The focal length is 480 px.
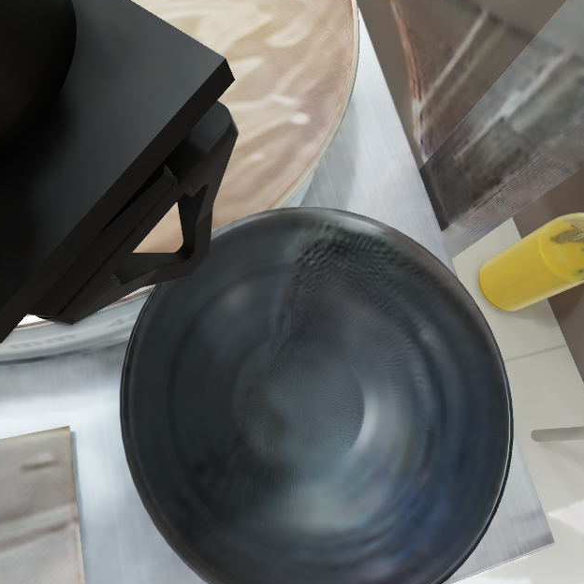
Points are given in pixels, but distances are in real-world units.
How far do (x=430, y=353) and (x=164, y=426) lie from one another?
14.4cm

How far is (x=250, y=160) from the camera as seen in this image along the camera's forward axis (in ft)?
0.903

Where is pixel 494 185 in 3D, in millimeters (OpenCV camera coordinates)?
(150, -79, 360)

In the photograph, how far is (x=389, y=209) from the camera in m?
0.385

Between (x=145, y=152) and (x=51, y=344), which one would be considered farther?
(x=51, y=344)

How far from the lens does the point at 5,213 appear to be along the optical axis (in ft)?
0.277

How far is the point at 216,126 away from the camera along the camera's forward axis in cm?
11.5

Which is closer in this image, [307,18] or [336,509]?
[336,509]

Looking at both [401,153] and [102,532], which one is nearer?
[102,532]

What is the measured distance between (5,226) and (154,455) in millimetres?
143

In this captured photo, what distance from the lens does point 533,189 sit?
0.385m

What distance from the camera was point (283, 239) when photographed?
0.249 meters

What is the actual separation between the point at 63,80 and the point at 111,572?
26.6 centimetres

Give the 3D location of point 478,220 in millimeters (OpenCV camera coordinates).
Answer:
(163, -63, 423)

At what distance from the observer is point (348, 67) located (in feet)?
1.037

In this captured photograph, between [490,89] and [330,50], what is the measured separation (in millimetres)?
121

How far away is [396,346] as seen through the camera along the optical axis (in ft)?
0.892
